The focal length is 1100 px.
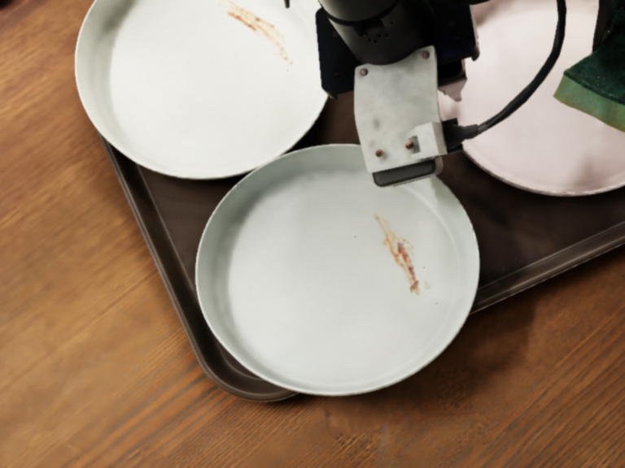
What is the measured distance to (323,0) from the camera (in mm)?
634

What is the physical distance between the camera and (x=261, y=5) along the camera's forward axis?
0.814 metres

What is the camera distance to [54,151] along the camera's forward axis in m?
0.791

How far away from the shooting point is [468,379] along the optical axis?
0.711 m

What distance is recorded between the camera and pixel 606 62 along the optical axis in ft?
2.362

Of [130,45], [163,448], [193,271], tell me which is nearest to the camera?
[163,448]

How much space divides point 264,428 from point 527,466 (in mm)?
167

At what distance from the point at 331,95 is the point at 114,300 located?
0.662 ft

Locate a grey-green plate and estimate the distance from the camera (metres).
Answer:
(404, 265), 0.728 metres

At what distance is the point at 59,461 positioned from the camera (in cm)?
69.8

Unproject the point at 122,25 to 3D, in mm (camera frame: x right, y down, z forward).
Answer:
(-140, -154, 807)

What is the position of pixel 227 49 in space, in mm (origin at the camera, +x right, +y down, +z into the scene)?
(-62, -136, 803)

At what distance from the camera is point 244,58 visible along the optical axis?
80.1 cm

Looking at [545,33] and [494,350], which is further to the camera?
[545,33]

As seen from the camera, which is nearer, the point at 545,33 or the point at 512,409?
the point at 512,409

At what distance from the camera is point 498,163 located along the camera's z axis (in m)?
0.767

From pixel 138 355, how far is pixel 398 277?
0.588ft

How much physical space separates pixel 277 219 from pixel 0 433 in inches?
9.06
